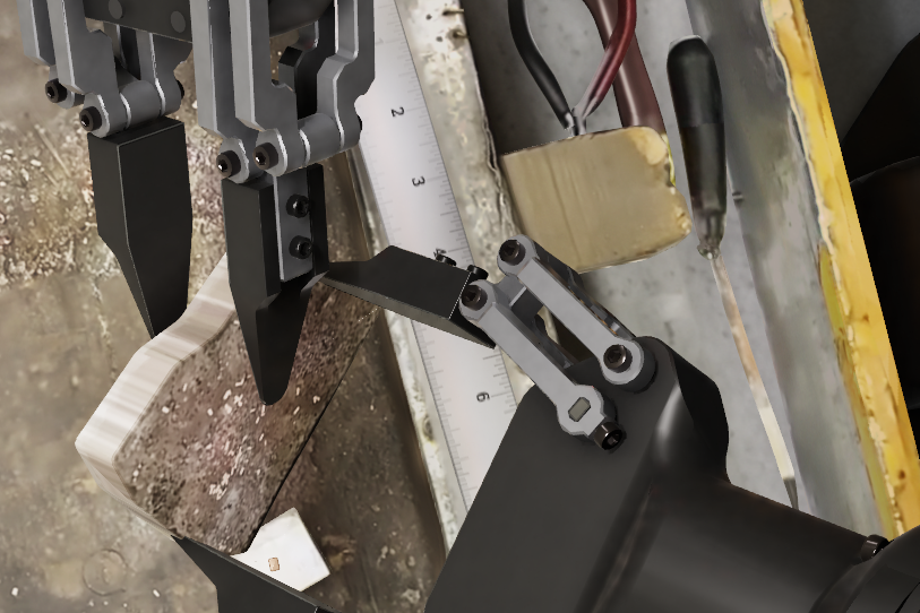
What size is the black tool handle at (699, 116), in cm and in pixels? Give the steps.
True size ~ 9.5 cm
Opposite edges: (685, 36), (721, 240)
Apparent size = sqrt((721 - 685)**2 + (240 - 36)**2) = 207 px
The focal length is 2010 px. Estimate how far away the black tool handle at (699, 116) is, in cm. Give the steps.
Distance from the camera = focal length * true size / apparent size = 2010 * 9.5 / 207 = 92.2 cm
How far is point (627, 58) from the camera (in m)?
0.928
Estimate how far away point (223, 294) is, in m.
0.485
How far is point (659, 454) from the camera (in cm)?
41.0
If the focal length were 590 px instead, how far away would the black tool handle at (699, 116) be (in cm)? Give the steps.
Distance from the camera = focal length * true size / apparent size = 590 * 9.5 / 207 = 27.1 cm
